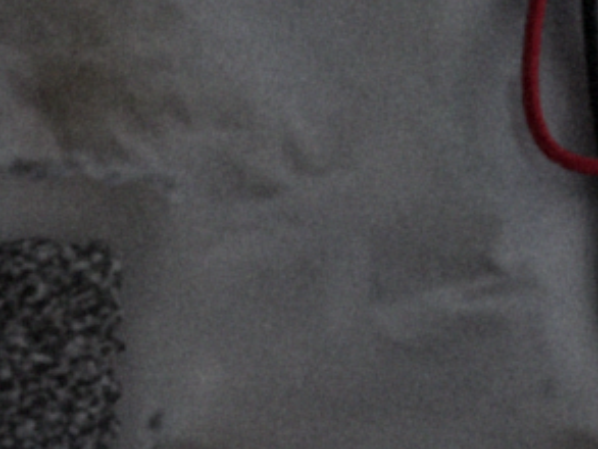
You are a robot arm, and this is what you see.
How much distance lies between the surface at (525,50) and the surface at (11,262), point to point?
About 10.8 centimetres apart.
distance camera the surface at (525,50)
Approximately 24.7 centimetres.
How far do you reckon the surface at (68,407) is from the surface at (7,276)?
~2.8 centimetres
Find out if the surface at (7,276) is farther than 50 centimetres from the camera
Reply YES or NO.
NO
